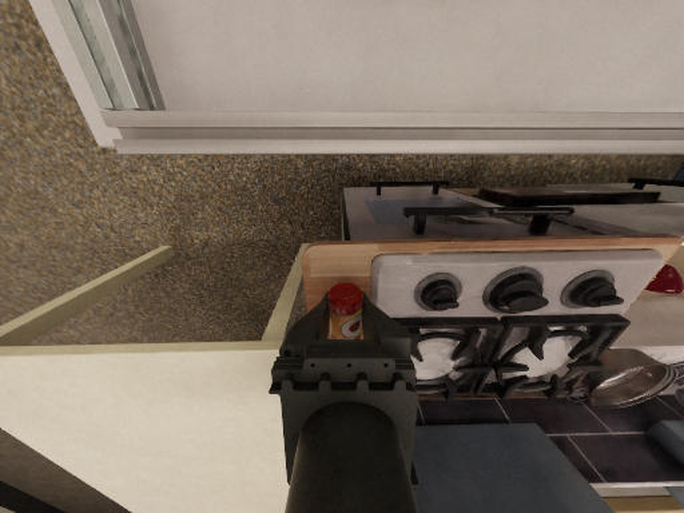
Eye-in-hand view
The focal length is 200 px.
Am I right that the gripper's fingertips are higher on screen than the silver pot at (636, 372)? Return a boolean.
True.
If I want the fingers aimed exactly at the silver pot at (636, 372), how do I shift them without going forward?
41.6 centimeters to the right / 13.8 centimeters down.
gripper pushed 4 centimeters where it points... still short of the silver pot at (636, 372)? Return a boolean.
True
